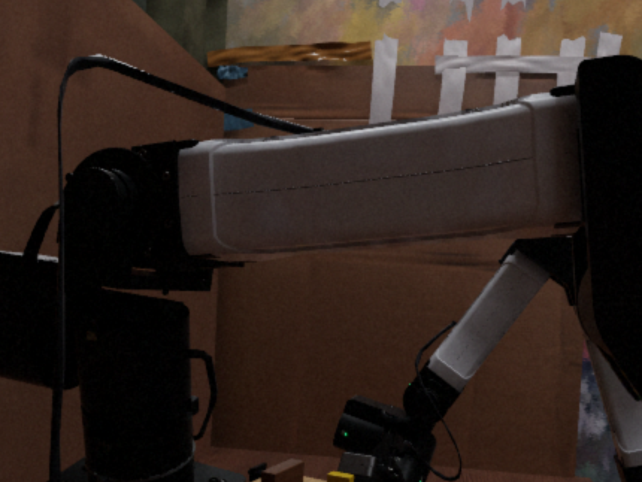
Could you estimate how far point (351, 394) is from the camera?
1.292m

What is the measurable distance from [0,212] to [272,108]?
772mm

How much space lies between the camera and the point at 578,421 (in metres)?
1.200

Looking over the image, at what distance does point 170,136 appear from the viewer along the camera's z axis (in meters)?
1.113

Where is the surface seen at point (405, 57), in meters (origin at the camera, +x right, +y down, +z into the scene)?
(0.189, -0.395, 1.352)

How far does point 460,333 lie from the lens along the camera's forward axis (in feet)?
2.375

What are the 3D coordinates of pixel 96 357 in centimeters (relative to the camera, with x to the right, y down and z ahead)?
(-10.9, 5.8, 30.3)

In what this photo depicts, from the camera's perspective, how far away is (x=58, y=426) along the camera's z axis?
0.707ft

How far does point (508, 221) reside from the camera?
0.818 ft

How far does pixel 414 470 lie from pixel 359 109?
33.89 inches

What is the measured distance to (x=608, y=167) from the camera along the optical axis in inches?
8.55

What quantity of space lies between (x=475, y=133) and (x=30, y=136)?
25.69 inches

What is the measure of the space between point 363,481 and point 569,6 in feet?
3.619

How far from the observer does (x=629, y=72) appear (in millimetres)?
218

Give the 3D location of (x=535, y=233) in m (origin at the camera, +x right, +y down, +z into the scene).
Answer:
(0.098, -0.003, 0.268)

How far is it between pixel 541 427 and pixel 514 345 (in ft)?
0.593

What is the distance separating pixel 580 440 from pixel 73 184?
120.2cm

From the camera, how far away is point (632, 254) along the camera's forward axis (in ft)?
0.693
